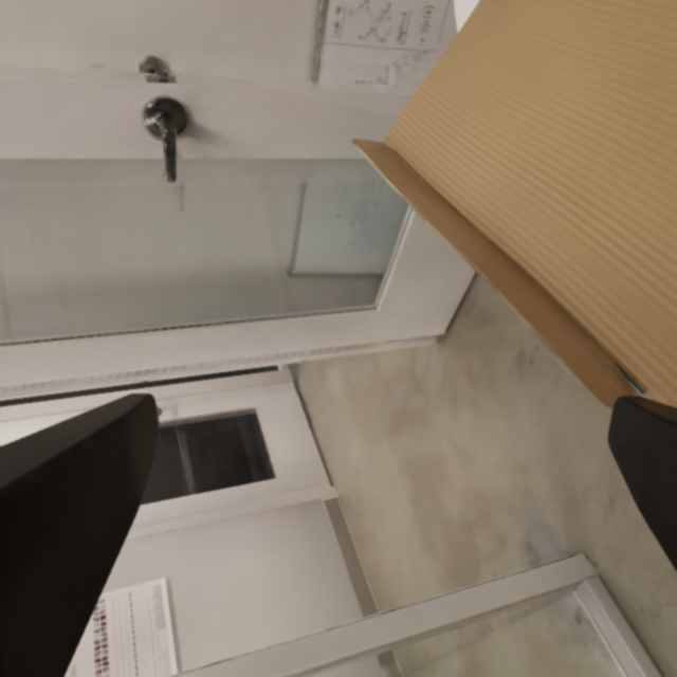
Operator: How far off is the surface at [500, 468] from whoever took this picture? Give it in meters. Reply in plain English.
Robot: The surface at [500, 468] has a depth from the camera of 1.92 m.
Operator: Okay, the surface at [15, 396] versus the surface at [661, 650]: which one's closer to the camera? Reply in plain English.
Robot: For the surface at [15, 396] versus the surface at [661, 650], closer to the camera is the surface at [661, 650].
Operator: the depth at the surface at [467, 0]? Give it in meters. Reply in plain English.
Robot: The estimated depth of the surface at [467, 0] from the camera is 0.63 m.
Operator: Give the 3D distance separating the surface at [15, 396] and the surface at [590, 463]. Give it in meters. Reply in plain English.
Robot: The 3D distance between the surface at [15, 396] and the surface at [590, 463] comes to 1.69 m.
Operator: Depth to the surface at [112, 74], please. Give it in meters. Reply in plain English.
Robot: The surface at [112, 74] sits 1.12 m from the camera.
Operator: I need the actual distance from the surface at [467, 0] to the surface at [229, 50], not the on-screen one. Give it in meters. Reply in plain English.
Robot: Taking depth into account, the surface at [467, 0] and the surface at [229, 50] are 0.88 m apart.
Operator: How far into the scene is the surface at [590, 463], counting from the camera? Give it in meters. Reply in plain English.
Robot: The distance between the lens and the surface at [590, 463] is 1.53 m.
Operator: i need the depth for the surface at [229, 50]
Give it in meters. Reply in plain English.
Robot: The estimated depth of the surface at [229, 50] from the camera is 1.36 m.
